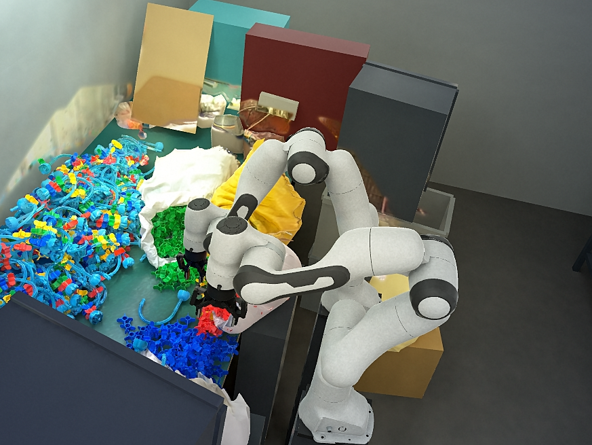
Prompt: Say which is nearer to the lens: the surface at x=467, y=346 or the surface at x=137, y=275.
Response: surface at x=137, y=275

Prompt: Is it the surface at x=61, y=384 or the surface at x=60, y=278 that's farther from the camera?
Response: surface at x=60, y=278

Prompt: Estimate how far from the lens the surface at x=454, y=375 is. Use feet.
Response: 10.2

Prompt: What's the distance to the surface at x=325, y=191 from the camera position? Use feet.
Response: 9.4

